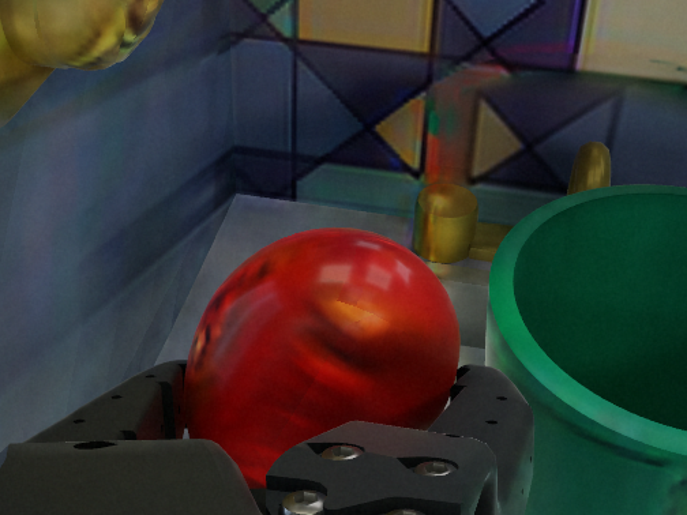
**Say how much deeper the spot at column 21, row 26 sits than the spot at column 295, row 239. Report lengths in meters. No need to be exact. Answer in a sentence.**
Compared with the spot at column 295, row 239, the spot at column 21, row 26 is farther from the lens by 0.03 m.

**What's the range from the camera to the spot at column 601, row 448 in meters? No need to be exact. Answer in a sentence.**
Relative to the camera, the spot at column 601, row 448 sits at a depth of 0.23 m.

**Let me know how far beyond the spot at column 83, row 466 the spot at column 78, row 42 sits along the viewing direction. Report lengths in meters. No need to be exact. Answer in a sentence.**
The depth gap between the spot at column 83, row 466 and the farther spot at column 78, row 42 is 0.10 m.

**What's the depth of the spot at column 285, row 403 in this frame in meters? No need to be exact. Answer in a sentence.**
In this image, the depth of the spot at column 285, row 403 is roughly 0.16 m.

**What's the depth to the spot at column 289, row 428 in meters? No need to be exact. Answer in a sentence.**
From where the picture was taken, the spot at column 289, row 428 is about 0.16 m away.

